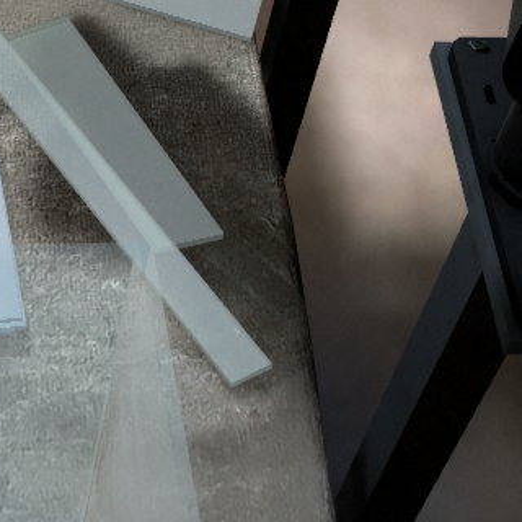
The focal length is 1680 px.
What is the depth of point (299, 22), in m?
1.440
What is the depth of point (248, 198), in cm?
89.5
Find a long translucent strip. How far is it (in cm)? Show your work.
Pixel: (118, 217)
Edge pixels: (81, 197), (114, 171)
Span in the image = sqrt((114 - 81)**2 + (197 - 171)**2) = 42 px
Real span ~ 2.3 cm
Depth = focal length * real span / span in the image = 1680 * 2.3 / 42 = 92.0 cm
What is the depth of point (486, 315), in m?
0.991
